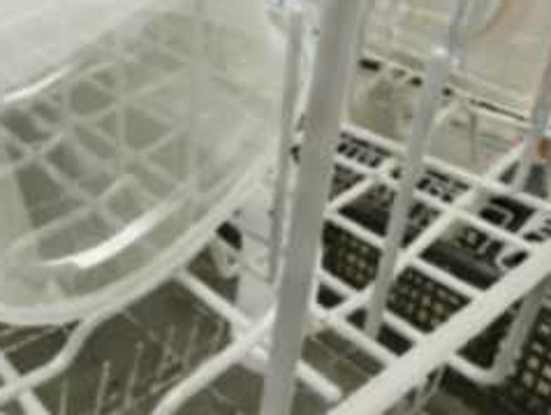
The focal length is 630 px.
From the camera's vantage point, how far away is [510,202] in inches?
22.16

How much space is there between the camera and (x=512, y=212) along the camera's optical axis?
564mm

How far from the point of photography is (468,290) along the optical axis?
8.45 inches

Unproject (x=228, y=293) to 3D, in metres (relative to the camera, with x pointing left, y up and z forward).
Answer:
(0.062, -0.103, 0.789)

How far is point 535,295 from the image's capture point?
17.3cm

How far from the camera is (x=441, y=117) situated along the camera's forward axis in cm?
28.0

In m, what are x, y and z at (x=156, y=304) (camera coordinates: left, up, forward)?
(0.142, -0.114, 0.748)

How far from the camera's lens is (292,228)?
0.243ft

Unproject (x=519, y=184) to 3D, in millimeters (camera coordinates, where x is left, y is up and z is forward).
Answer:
(-80, 9, 235)

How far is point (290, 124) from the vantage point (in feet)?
0.574

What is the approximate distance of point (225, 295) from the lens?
785 millimetres

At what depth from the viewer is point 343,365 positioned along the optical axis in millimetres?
717
